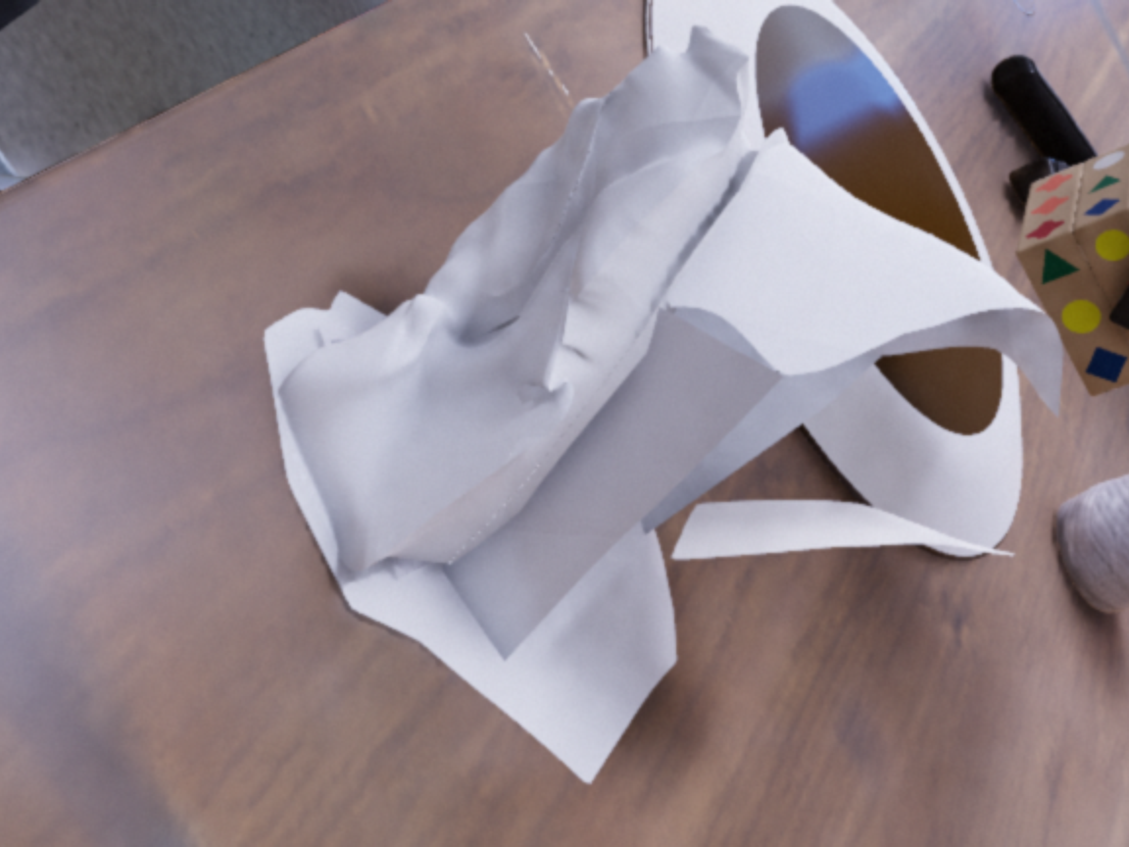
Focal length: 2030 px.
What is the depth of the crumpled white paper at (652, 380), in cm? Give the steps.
Actual size ≈ 15.6 cm
Endpoints: (356, 611), (873, 208)
Apparent size = √((873 − 356)² + (611 − 208)²) = 656 px
Depth = focal length × actual size / apparent size = 2030 × 15.6 / 656 = 48.3 cm
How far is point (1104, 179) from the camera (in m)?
0.651
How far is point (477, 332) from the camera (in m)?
0.470
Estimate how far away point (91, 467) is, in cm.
40.2
